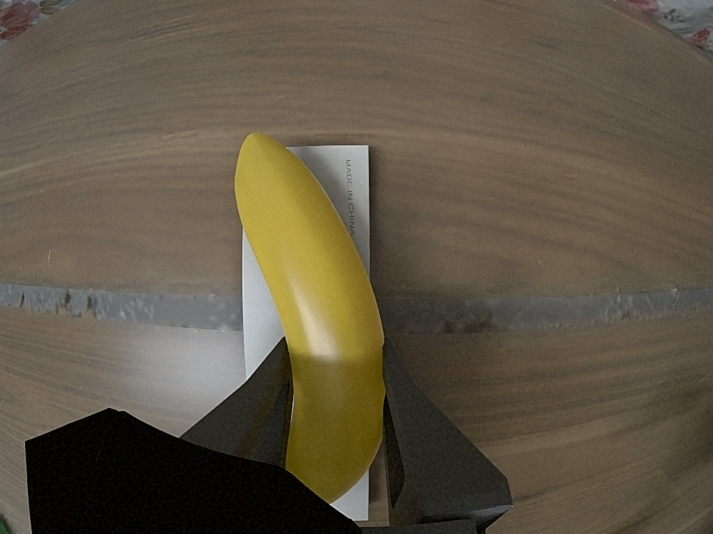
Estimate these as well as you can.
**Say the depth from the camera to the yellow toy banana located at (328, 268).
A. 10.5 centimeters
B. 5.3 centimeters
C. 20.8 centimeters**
A.

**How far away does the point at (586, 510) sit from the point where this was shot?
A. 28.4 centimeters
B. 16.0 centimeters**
B.

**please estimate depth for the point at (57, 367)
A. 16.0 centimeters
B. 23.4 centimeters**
A.

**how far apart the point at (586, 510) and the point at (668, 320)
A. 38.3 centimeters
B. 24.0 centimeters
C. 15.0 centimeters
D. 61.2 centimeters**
C.

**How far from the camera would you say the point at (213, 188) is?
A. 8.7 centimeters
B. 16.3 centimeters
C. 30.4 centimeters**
B.

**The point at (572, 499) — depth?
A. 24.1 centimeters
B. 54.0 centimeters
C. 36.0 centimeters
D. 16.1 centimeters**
D.

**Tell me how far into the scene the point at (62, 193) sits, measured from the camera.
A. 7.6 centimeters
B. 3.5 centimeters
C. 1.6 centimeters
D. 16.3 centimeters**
D.

